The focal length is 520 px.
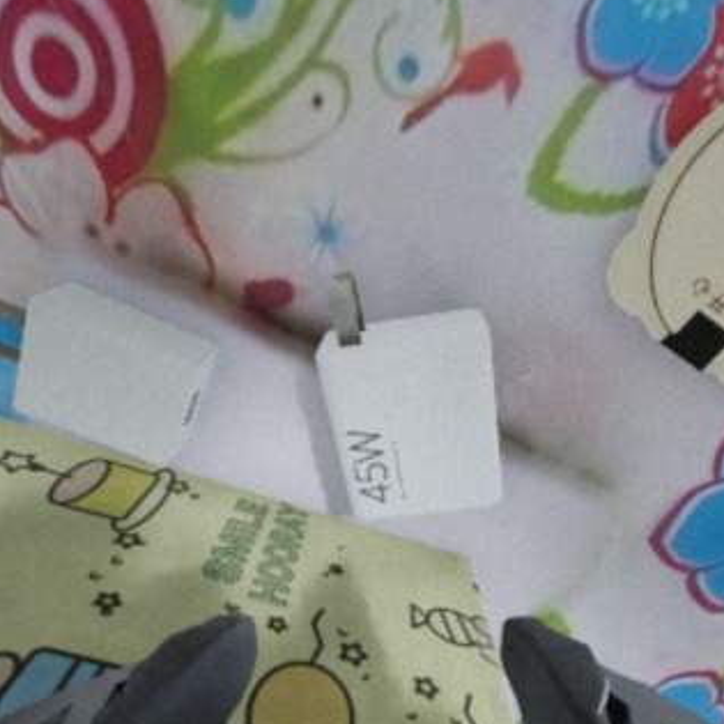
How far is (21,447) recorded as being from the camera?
0.177 metres

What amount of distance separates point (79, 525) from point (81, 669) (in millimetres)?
50

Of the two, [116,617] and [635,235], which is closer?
[116,617]

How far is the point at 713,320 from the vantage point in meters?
0.146

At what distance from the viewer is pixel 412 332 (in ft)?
0.487

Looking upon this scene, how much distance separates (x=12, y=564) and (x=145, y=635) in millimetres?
39

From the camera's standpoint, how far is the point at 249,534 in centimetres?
16.8

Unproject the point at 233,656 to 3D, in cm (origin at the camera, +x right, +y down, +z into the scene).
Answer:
(-1.8, 4.2, 7.0)

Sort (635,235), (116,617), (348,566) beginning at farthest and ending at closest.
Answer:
(348,566) → (635,235) → (116,617)

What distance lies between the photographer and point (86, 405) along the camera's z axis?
159mm

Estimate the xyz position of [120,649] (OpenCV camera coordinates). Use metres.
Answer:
(-0.055, 0.066, 0.116)

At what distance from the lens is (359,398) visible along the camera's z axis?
0.472 feet

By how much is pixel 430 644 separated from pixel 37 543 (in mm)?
111

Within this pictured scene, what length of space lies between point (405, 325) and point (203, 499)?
9.1 centimetres

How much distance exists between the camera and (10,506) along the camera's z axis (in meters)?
0.150

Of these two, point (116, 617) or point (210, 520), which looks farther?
point (210, 520)

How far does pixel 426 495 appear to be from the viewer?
153mm
